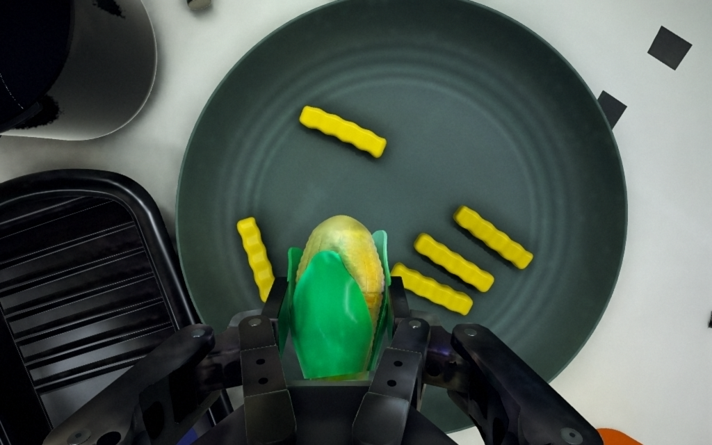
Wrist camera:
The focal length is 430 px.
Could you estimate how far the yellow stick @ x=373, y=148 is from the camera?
25.0cm

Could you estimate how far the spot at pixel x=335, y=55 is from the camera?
25.0cm

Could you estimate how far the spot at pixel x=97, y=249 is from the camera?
28.0cm

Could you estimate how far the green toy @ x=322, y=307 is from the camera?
17.1cm

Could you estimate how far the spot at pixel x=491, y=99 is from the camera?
25.5cm

